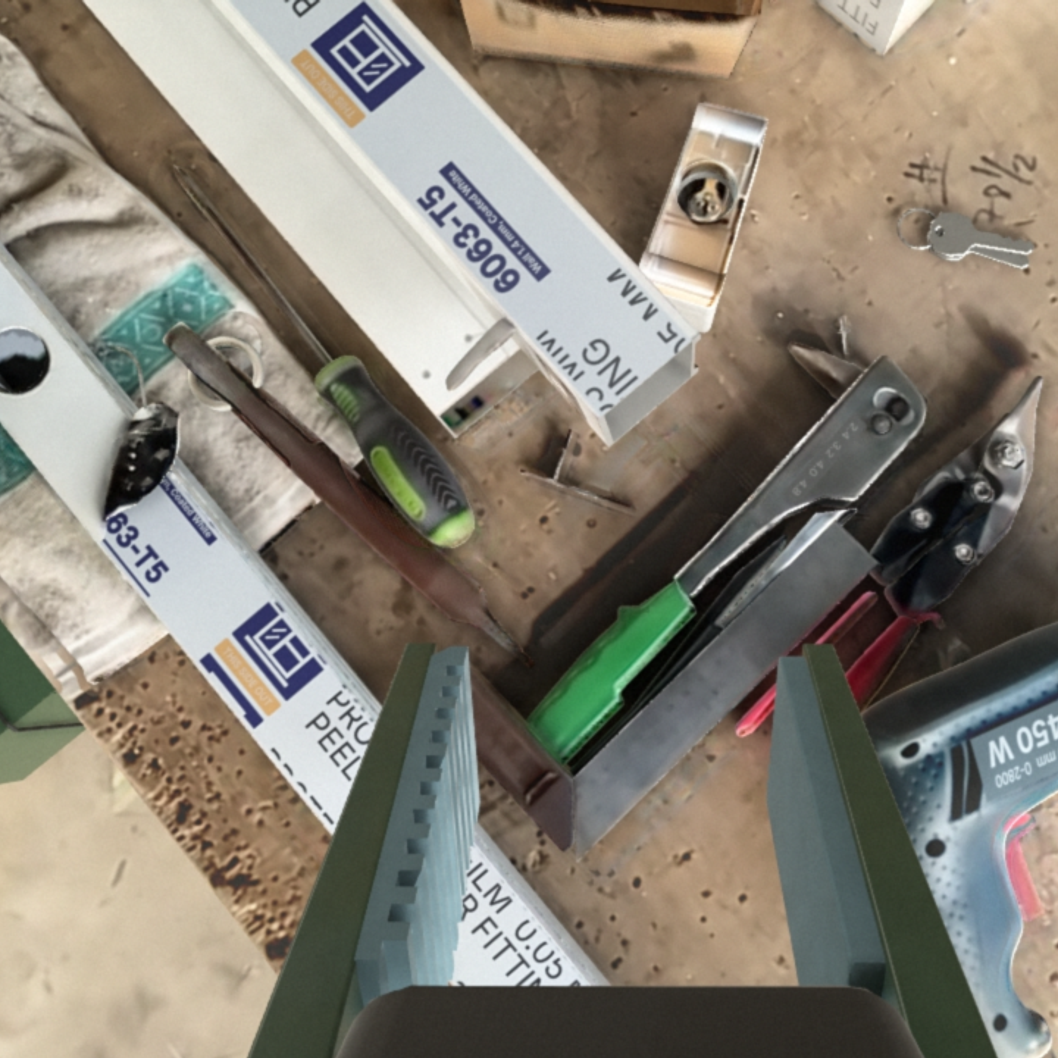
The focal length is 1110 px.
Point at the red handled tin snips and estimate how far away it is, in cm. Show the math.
Pixel: (997, 466)
Opposite edges: (901, 512), (978, 563)
Apparent size = √((978 − 901)² + (563 − 512)²) = 92 px
Real size ≈ 4.5 cm
Distance from the camera = focal length × real size ÷ apparent size = 1110 × 4.5 ÷ 92 = 54.3 cm
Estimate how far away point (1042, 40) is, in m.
0.590
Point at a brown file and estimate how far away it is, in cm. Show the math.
Pixel: (419, 557)
Opposite edges: (169, 331), (533, 665)
Apparent size = √((533 − 169)² + (665 − 331)²) = 494 px
Real size ≈ 25.1 cm
Distance from the camera = focal length × real size ÷ apparent size = 1110 × 25.1 ÷ 494 = 56.4 cm
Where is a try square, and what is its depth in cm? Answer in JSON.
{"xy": [717, 676], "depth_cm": 53.1}
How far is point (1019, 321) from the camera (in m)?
0.574
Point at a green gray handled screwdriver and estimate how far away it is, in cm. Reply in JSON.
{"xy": [437, 501], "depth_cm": 53.4}
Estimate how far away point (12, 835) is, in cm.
138.4
